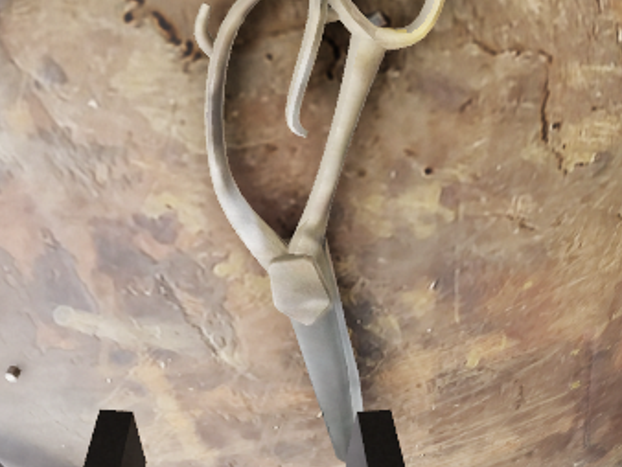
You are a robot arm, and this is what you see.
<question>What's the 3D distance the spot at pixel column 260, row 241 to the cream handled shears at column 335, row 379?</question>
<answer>0.082 m</answer>
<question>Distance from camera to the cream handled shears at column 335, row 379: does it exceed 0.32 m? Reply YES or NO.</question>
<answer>NO</answer>
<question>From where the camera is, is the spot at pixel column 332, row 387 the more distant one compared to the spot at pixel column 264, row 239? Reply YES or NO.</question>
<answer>YES</answer>
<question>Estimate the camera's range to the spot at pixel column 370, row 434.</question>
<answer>0.086 m</answer>
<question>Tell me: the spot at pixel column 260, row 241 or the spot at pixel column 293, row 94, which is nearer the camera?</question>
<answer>The spot at pixel column 293, row 94</answer>
